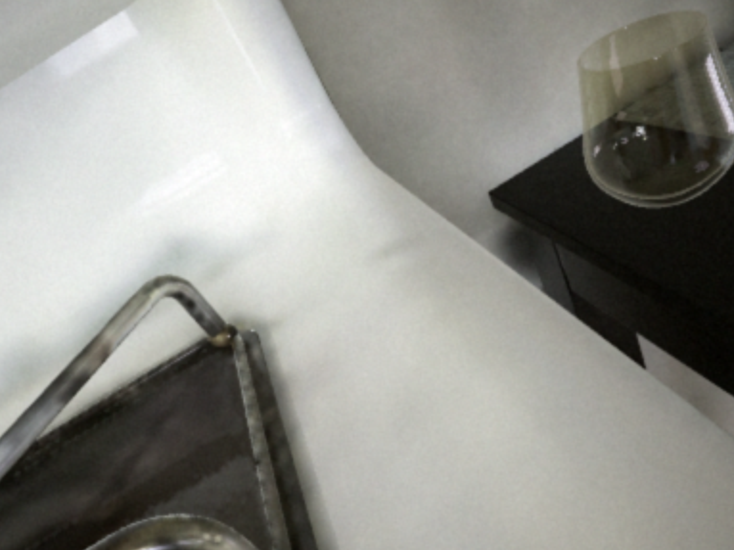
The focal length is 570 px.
- please estimate depth for the point at <181, 437>
a) 0.420 m
b) 0.285 m
c) 0.193 m
- c)
- distance camera the clear drinking glass at <662, 150>
a) 0.362 m
b) 0.658 m
- a)
- Given 0.3 m, is the point at <52, 451> nearer the camera than that?
a) Yes
b) No
- a)
- Which has more distance from the camera: the point at <618, 284> or the point at <280, 506>?
a) the point at <618, 284>
b) the point at <280, 506>
- a)
- Guess how far the point at <227, 508> is from the lens.
a) 0.063 m
b) 0.162 m
c) 0.101 m
- b)
